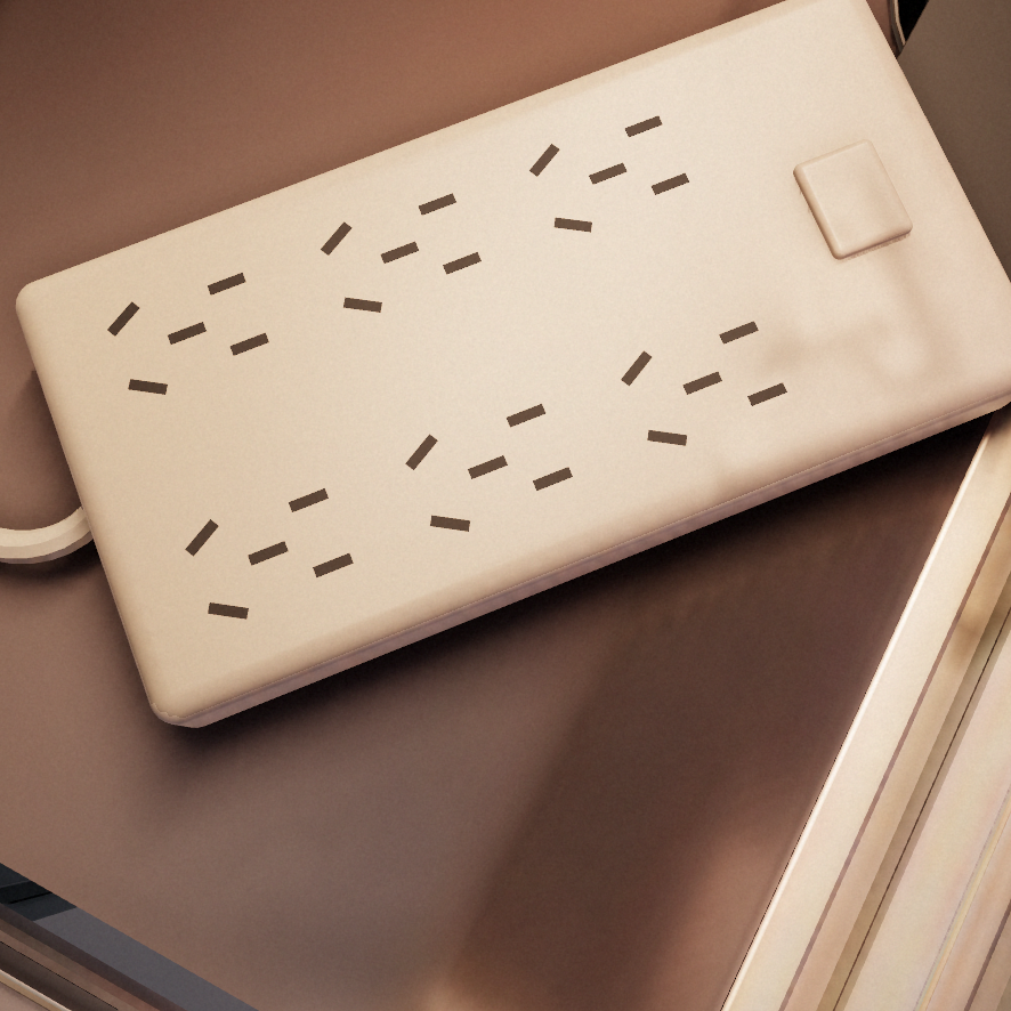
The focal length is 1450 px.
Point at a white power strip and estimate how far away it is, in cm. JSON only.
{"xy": [721, 336], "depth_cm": 26.5}
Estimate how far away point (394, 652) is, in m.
0.281
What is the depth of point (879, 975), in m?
0.268
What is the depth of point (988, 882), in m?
0.271
